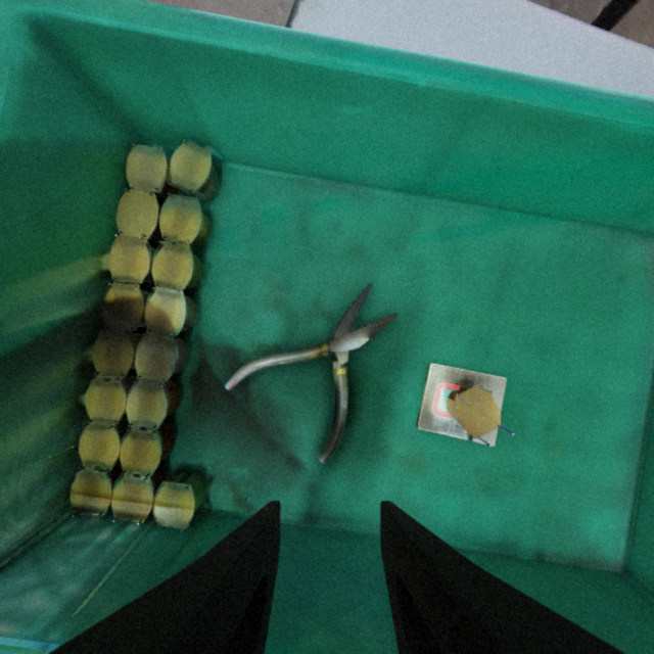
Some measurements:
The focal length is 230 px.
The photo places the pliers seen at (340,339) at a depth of 163 mm.
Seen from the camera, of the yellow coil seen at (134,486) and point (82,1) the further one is the yellow coil seen at (134,486).
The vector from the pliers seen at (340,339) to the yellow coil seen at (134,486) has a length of 166 mm.
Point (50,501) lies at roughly 141 mm from the camera.
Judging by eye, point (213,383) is 171 mm from the camera.
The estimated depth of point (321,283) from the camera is 173 mm.
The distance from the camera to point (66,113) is 122 mm.
